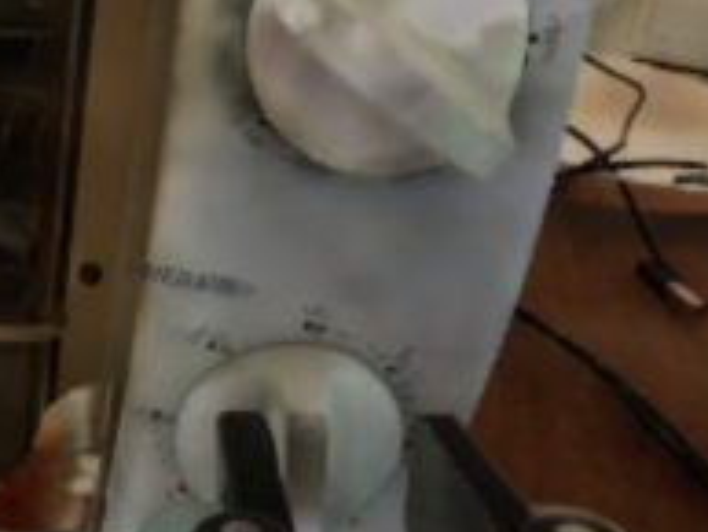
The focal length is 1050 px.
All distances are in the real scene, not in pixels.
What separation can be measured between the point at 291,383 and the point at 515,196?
0.153ft

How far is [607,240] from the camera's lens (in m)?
0.49

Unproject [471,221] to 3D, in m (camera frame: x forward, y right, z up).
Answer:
(0.178, 0.018, 0.007)

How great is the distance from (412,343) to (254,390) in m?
0.03

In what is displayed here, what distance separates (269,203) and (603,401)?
0.714 feet

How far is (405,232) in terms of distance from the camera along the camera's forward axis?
17.7 cm

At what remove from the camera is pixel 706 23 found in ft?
5.16

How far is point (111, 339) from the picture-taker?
0.20m

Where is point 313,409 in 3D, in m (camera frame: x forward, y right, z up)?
(0.169, -0.007, -0.023)

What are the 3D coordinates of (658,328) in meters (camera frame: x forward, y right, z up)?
(0.417, 0.109, -0.023)

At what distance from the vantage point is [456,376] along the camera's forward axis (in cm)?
19.1

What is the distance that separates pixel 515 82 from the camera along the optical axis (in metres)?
0.16

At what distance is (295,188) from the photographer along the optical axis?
6.69 inches

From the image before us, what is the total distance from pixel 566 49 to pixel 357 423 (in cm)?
7.0

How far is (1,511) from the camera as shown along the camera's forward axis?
0.628 ft

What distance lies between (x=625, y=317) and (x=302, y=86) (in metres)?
0.29

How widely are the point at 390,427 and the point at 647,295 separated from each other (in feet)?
0.90

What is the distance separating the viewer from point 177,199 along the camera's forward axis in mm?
167
